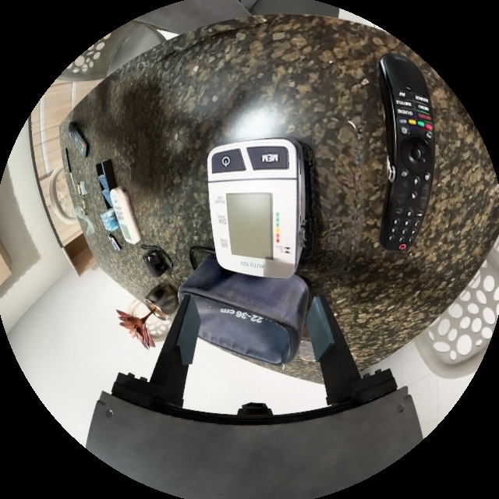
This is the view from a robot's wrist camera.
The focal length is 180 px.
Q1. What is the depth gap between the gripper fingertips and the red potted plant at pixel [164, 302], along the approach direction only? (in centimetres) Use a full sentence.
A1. The remaining forward travel before the fingers are even with the red potted plant at pixel [164, 302] is 16.6 centimetres.

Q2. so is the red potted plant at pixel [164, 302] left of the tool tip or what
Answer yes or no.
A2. yes

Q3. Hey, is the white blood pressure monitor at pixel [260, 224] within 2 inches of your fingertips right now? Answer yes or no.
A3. no

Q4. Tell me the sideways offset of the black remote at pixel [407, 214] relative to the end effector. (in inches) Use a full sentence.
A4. I need to move sideways to line up with the black remote at pixel [407, 214], and the move is 5.3 inches to the right.

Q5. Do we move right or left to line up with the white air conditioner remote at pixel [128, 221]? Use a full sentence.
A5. In the photo, the white air conditioner remote at pixel [128, 221] is found to the left of the gripper.

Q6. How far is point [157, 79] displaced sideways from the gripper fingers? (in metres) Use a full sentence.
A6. The lateral move that lines the hand up with point [157, 79] is 0.130 metres to the left.

